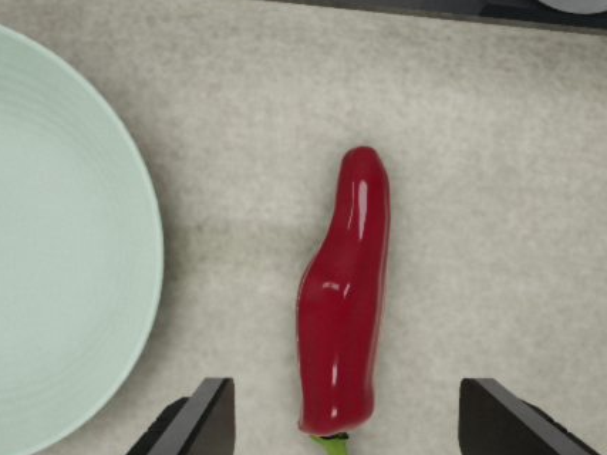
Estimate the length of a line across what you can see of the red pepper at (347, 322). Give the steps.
Real span: about 3.9 cm
Opposite edges: (295, 321), (382, 323)
Span in pixels = sqrt((382 - 295)^2 + (323 - 321)^2) = 87 px
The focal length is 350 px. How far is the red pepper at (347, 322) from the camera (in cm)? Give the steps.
Distance = focal length * real span / span in pixels = 350 * 3.9 / 87 = 15.7 cm
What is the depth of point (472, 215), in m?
0.185
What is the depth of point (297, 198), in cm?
18.3
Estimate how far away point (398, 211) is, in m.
0.184
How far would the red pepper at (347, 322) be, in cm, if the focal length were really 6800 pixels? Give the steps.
Distance = focal length * real span / span in pixels = 6800 * 3.9 / 87 = 304.8 cm
